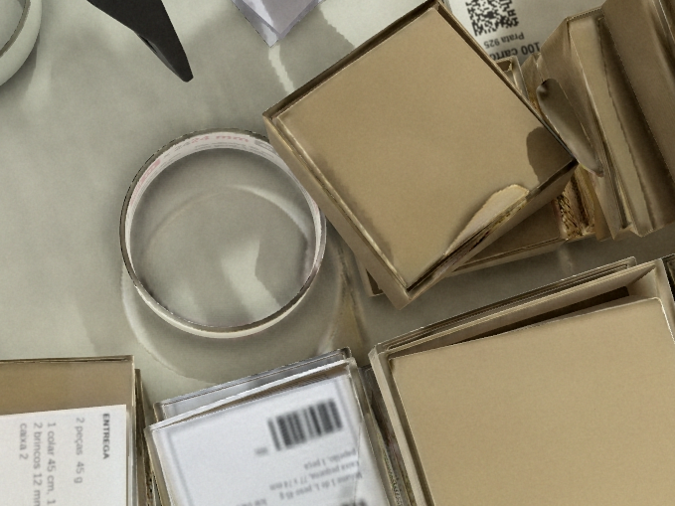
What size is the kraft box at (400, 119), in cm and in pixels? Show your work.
True size ~ 8.5 cm
Edge pixels: (351, 51), (490, 243)
Size in pixels = sqrt((490 - 351)**2 + (243 - 51)**2) = 237 px
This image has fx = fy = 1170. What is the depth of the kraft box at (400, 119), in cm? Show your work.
Distance from the camera = focal length * true size / size in pixels = 1170 * 8.5 / 237 = 42.0 cm
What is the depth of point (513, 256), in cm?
45.8
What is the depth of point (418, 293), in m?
0.412
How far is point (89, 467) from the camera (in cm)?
38.7
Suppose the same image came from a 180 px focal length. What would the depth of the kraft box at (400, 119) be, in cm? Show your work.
Distance from the camera = focal length * true size / size in pixels = 180 * 8.5 / 237 = 6.5 cm
